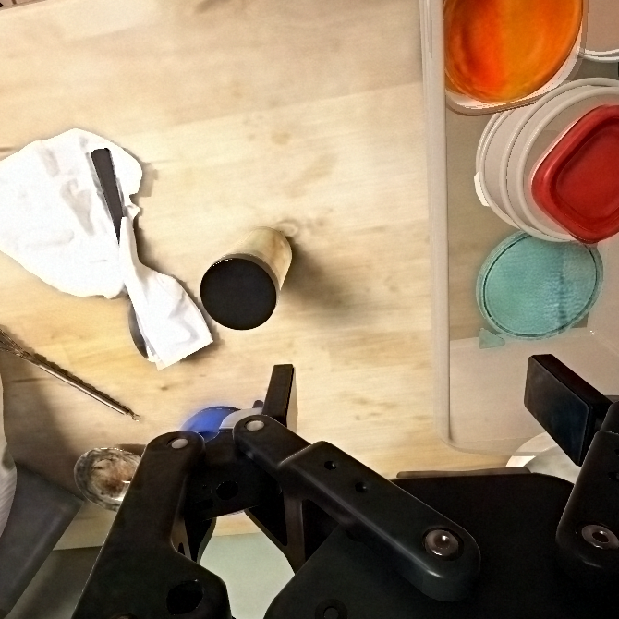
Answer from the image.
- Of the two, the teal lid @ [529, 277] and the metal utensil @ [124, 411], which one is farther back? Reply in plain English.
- Of the teal lid @ [529, 277] and the metal utensil @ [124, 411], the one farther from the camera is the metal utensil.
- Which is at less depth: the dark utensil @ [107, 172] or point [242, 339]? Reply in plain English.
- When the dark utensil @ [107, 172] and point [242, 339] are compared by distance to the camera, the closer is the dark utensil @ [107, 172].
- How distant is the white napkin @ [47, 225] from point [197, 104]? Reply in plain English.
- Point [197, 104] and the white napkin @ [47, 225] sit about 16.0 cm from each other.
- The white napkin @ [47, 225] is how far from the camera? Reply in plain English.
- The scene depth at the white napkin @ [47, 225] is 36.2 cm.
